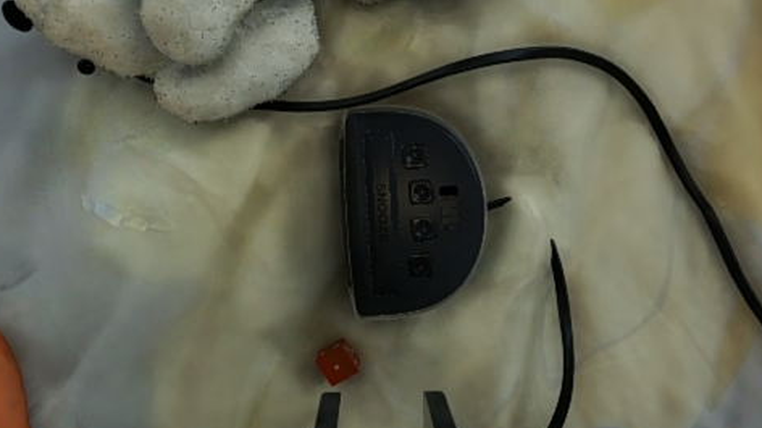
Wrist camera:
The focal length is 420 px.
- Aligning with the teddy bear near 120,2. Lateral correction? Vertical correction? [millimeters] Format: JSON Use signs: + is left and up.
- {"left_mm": 96, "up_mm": 146}
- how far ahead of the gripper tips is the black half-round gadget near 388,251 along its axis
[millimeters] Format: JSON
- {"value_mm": 36}
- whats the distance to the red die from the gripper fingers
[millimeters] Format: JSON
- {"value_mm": 65}
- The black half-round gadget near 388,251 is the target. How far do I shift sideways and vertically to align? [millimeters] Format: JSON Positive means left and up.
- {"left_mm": -4, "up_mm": 49}
